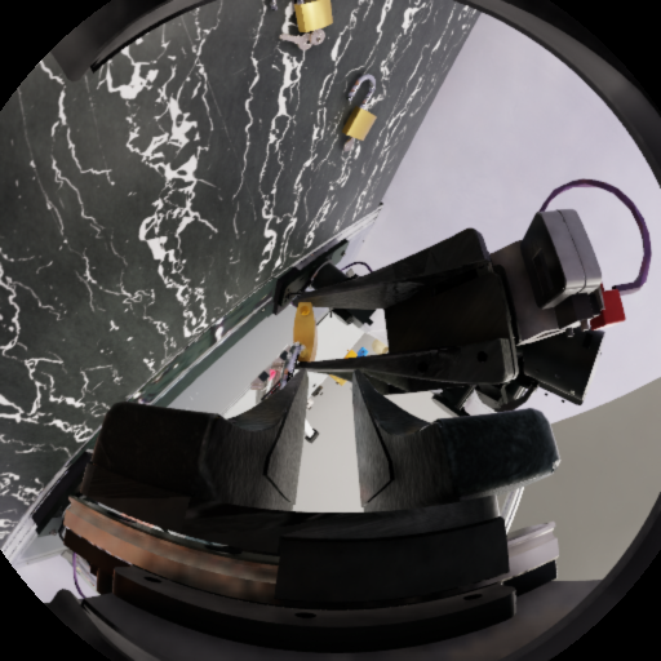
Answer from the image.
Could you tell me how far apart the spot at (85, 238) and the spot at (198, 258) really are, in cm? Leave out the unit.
13
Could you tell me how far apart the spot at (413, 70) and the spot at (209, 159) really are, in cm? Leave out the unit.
33
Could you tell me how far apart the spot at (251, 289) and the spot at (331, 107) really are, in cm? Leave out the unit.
28
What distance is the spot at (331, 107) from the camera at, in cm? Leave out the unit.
22
